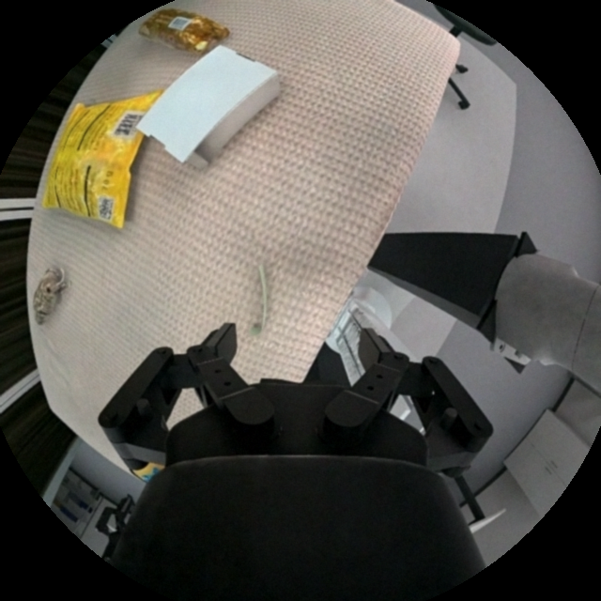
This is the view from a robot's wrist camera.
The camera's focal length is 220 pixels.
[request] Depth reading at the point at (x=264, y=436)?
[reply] 54mm
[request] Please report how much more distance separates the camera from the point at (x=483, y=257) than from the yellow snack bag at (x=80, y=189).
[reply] 123mm
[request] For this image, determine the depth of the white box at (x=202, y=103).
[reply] 138mm
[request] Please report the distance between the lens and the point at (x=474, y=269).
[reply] 279mm
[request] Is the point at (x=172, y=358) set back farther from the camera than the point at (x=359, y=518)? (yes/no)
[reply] Yes
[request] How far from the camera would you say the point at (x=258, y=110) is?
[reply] 173mm
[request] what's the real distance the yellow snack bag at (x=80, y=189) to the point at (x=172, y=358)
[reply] 252mm
